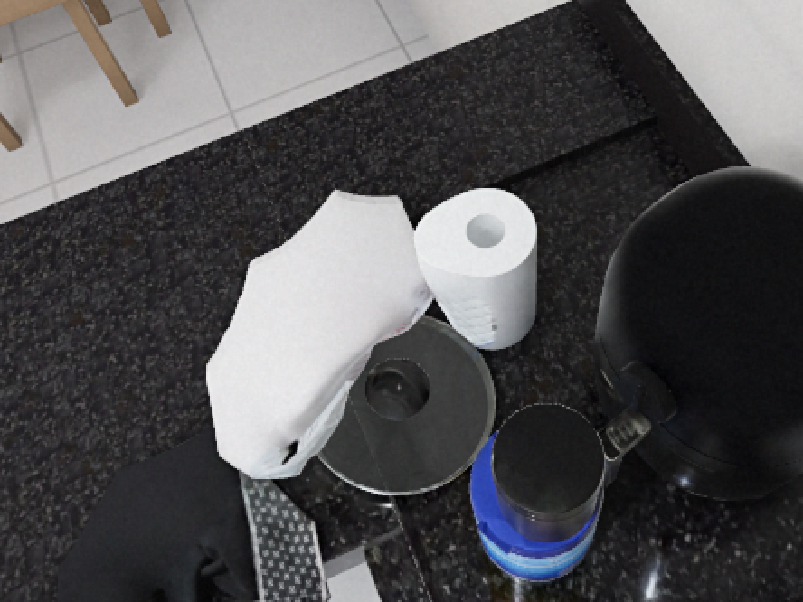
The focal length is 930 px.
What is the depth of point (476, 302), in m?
1.02
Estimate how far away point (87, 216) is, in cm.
126.0
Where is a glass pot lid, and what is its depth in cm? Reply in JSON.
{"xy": [444, 387], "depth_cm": 107.5}
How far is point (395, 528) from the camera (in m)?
1.02
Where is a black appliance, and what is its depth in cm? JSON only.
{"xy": [747, 346], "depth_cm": 78.3}
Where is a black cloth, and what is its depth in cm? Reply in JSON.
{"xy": [169, 583], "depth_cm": 99.5}
